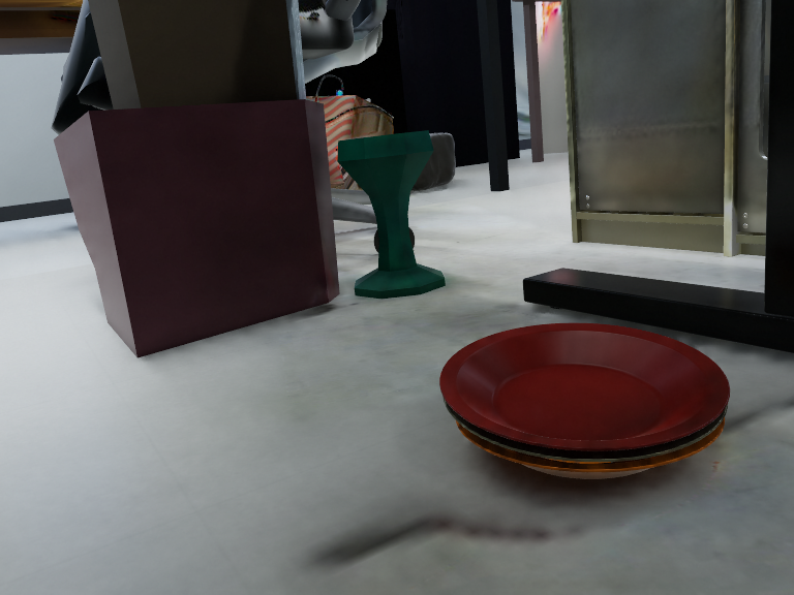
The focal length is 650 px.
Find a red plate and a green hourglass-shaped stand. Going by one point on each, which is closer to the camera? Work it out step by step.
Red plate: pixel (646, 387), depth ≈ 43.4 cm
Green hourglass-shaped stand: pixel (403, 158), depth ≈ 83.4 cm
Compare the depths: 43.4 < 83.4
Answer: red plate
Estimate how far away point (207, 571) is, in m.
0.334
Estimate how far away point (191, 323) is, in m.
0.763
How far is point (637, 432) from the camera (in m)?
0.385
